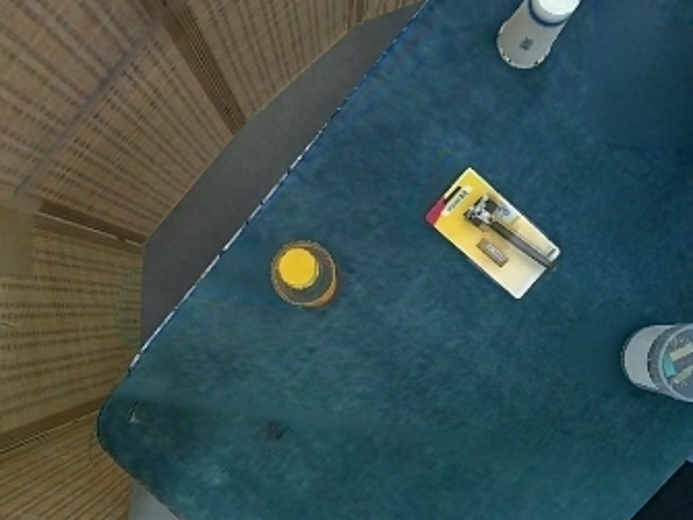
The true width of the razor is 10cm.
Along its longest axis, the razor measures 19cm.
Straight-line distance, the white paper cup at pixel (x=540, y=15) to the razor at pixel (x=499, y=245): 27cm.
